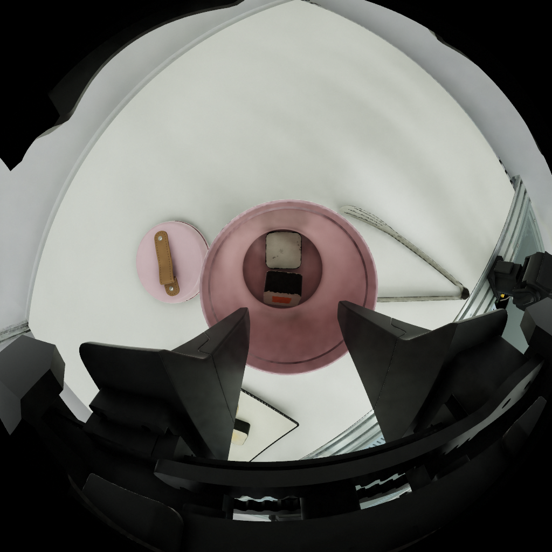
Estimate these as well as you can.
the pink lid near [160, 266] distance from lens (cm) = 24
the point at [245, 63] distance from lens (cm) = 23
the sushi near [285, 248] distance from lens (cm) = 23
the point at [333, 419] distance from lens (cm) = 30
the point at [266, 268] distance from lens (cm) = 26
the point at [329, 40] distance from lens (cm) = 22
